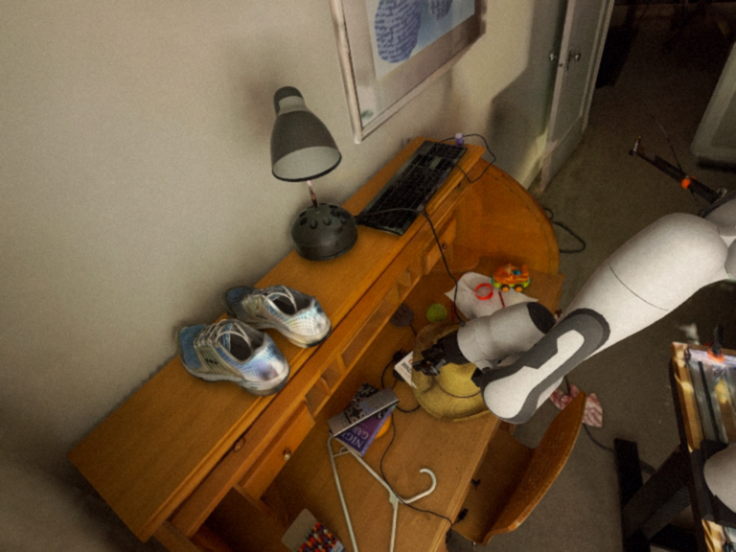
<question>I need to know if the white coat hanger at (x=394, y=500) is closer than 200 centimetres to the camera.</question>
<answer>Yes</answer>
<question>Depth of the black keyboard at (x=395, y=195) from the viewer?</question>
<answer>110.1 centimetres</answer>
<question>how far away is the black keyboard at (x=395, y=195) from the sneaker at (x=225, y=357)</question>
<answer>62.4 centimetres</answer>
